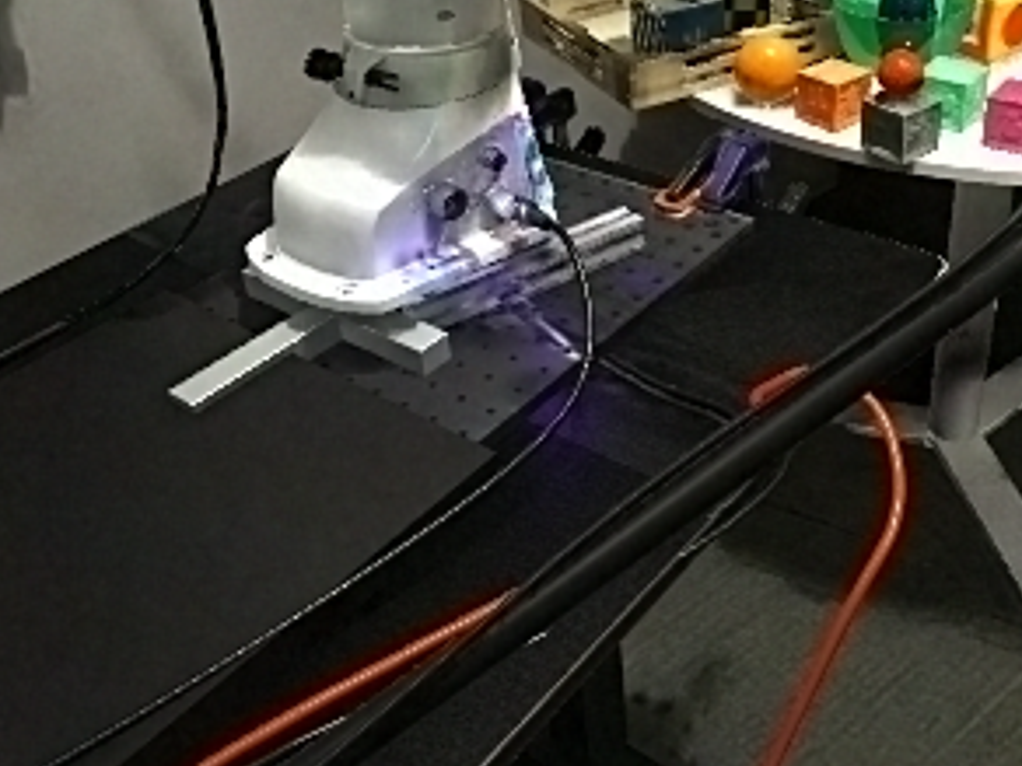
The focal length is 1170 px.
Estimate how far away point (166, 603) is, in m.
0.588
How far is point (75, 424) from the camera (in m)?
0.715
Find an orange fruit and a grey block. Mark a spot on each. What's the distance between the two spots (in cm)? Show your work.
Orange fruit: pixel (761, 64), depth ~ 119.9 cm
Grey block: pixel (908, 124), depth ~ 109.2 cm
Offset across the image ~ 14.5 cm
Depth offset = 119.9 - 109.2 = 10.7 cm
Straight-line distance = sqrt(offset across the image**2 + depth offset**2) = sqrt(14.5**2 + 10.7**2) = 18.0 cm
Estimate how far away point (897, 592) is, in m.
1.620
